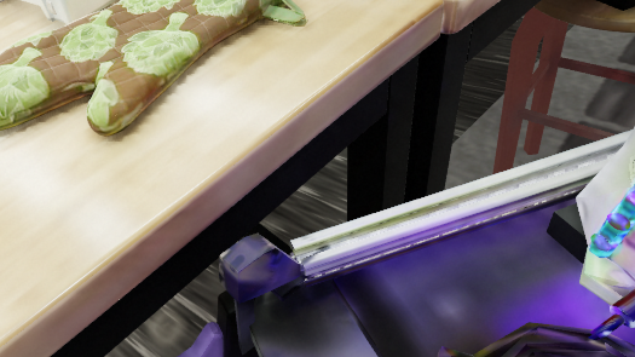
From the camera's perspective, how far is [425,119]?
64.5cm

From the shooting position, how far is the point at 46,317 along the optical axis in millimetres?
287

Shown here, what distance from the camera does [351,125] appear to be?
0.511 meters

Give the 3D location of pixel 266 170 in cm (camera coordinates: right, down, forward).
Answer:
(-4.6, -0.8, 40.7)

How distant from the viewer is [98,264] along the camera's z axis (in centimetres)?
30.7

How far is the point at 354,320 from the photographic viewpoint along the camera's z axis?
1.468 ft

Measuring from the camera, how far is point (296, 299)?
458mm

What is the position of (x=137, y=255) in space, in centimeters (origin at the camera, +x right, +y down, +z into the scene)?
(-12.2, 5.2, 32.8)

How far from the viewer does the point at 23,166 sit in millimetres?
362

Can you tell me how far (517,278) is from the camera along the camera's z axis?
1.544 feet

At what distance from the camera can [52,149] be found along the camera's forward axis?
1.232 ft

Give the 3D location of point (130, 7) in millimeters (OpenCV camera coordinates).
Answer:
(-197, -179, 485)

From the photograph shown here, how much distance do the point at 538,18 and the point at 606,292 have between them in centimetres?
85.4
